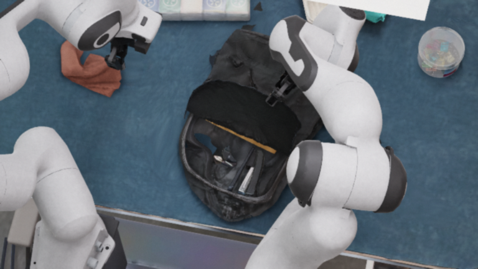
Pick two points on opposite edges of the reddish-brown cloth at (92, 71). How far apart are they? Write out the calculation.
Real span ≈ 16.1 cm
Edge pixels: (61, 56), (120, 84)
Span in the image = sqrt((120 - 61)^2 + (84 - 56)^2) = 65 px
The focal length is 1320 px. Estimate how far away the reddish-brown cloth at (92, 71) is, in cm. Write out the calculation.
Distance from the camera = focal length * real span / span in the image = 1320 * 16.1 / 65 = 327.0 cm
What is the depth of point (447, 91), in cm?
315.0
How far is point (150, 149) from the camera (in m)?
3.10
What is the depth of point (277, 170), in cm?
304.0
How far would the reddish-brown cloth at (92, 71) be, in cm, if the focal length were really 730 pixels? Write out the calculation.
Distance from the camera = focal length * real span / span in the image = 730 * 16.1 / 65 = 180.8 cm
